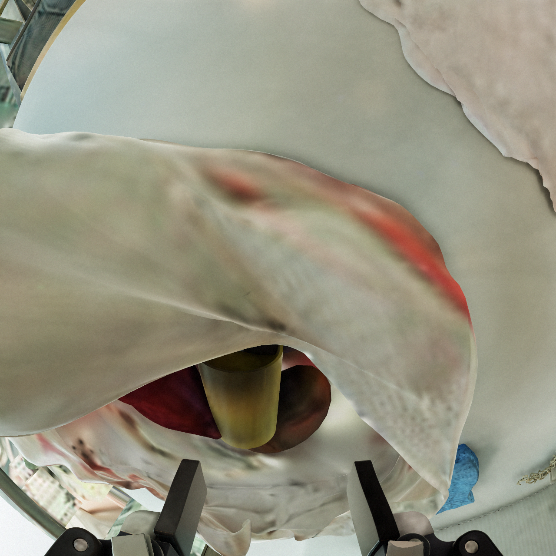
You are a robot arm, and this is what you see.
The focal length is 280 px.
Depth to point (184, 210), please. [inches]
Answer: 3.6
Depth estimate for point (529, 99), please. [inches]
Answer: 2.7
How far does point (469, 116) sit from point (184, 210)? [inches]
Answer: 5.3
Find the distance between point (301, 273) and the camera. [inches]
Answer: 3.6
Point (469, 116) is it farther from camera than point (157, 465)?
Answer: no
